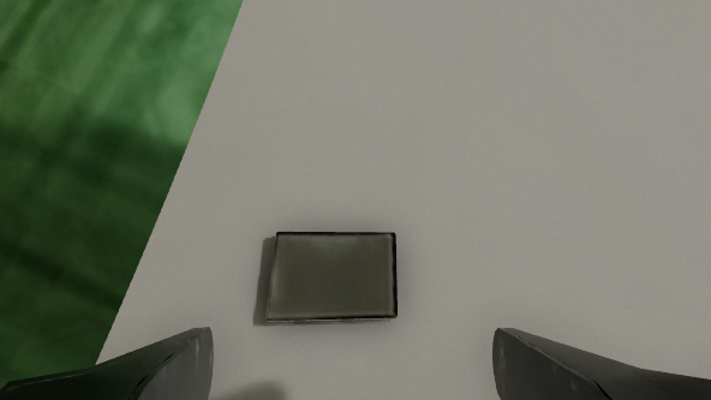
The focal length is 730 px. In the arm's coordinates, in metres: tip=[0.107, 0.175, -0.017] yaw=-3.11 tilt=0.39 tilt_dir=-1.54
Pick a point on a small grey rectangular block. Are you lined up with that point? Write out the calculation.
Small grey rectangular block: pixel (340, 284)
Going straight down, the gripper lands at: (346, 354)
Gap right in the image ≈ -0.002 m
Gap up in the image ≈ 0.012 m
Image right, in the arm's axes = (cos(yaw), sin(yaw)) = (cos(-3.11), sin(-3.11)) = (-1.000, -0.032)
Image up, in the arm's axes = (-sin(yaw), cos(yaw)) = (0.032, -1.000)
Move = gap right × image right + gap up × image up = -0.002 × (-1.000, -0.032) + 0.012 × (0.032, -1.000) = (0.002, -0.012) m
Target = tip + move = (0.107, 0.175) + (0.002, -0.012) = (0.109, 0.163) m
Distance to move = √(0.002² + (-0.012)²) = 0.012 m
Lined up (within 0.02 m)? 0.012 < 0.02, so yes
